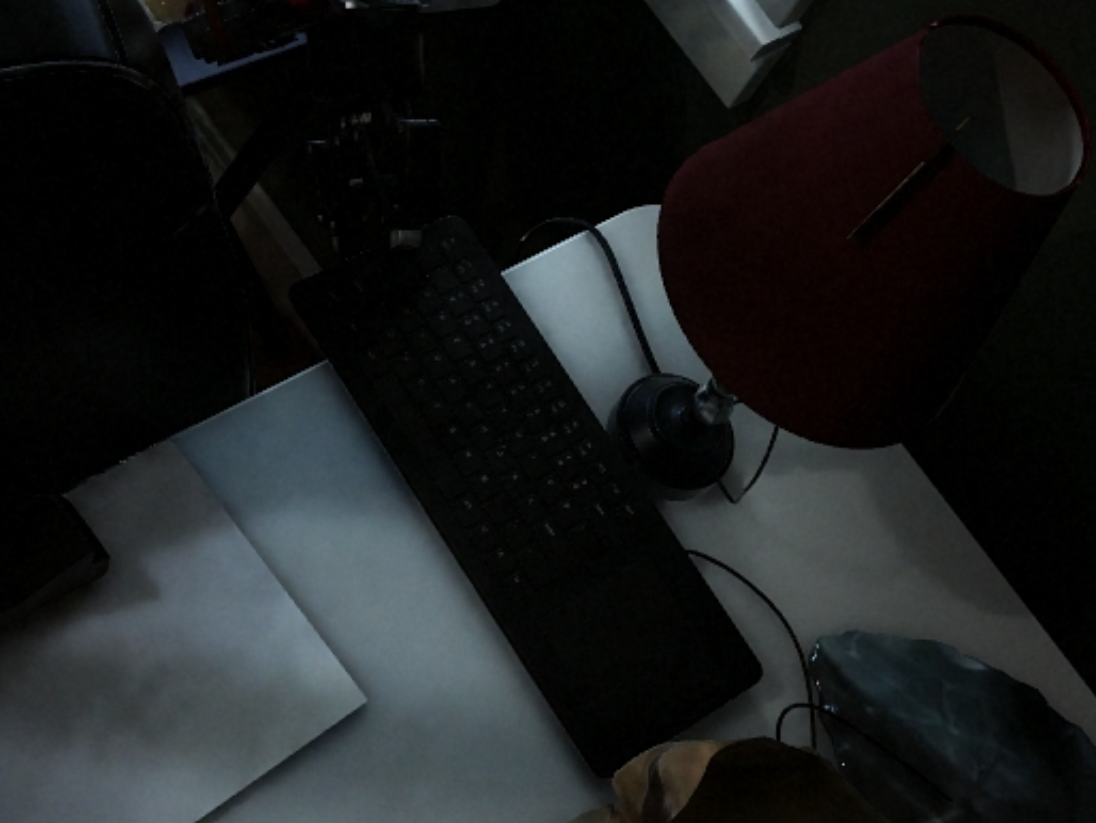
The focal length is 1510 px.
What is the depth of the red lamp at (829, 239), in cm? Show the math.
Physical size: about 19.2 cm
Edges: (762, 115), (929, 425)
Size in pixels = sqrt((929 - 762)^2 + (425 - 115)^2) = 352 px
Distance from the camera = focal length * physical size / size in pixels = 1510 * 19.2 / 352 = 82.4 cm
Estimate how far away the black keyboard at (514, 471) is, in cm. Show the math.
Physical size: about 37.2 cm
Edges: (369, 249), (684, 731)
Size in pixels = sqrt((684 - 369)^2 + (731 - 249)^2) = 576 px
Distance from the camera = focal length * physical size / size in pixels = 1510 * 37.2 / 576 = 97.5 cm
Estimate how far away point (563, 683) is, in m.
0.92
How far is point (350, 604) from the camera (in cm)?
90.8
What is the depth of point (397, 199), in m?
0.94
